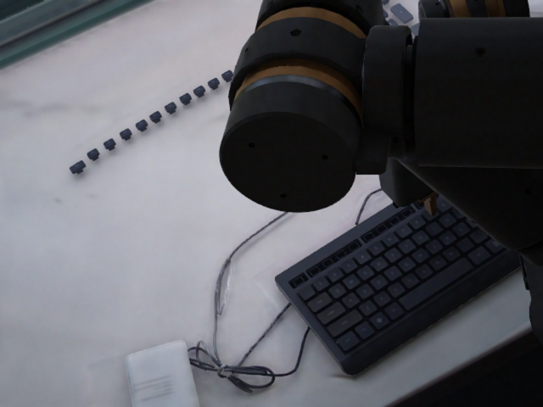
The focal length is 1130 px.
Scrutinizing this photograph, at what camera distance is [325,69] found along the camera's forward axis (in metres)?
0.689

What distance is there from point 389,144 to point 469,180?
14.4 cm

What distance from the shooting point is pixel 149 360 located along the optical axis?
1232 mm

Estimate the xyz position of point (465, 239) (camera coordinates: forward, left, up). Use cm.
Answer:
(127.2, -21.9, -4.1)

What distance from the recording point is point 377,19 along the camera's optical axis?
759 millimetres

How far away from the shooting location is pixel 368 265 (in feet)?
4.181

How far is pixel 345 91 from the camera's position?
26.97 inches

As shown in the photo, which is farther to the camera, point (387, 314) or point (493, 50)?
point (387, 314)

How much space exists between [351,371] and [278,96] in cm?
60.2

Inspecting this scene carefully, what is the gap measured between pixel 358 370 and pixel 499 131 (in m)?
0.589

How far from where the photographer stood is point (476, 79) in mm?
661

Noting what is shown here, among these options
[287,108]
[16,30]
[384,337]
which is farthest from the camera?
[16,30]

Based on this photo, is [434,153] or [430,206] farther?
[430,206]

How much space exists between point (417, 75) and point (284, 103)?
0.081m

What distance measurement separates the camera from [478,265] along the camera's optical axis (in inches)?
49.35

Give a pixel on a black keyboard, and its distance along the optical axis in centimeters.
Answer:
[405, 325], 122.6 centimeters

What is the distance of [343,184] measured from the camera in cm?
68.5

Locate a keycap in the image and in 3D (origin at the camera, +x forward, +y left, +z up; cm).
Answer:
[379,320], at (122.8, -11.8, -12.8)

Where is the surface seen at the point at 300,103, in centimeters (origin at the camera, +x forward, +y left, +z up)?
(65.9, -1.7, 5.8)
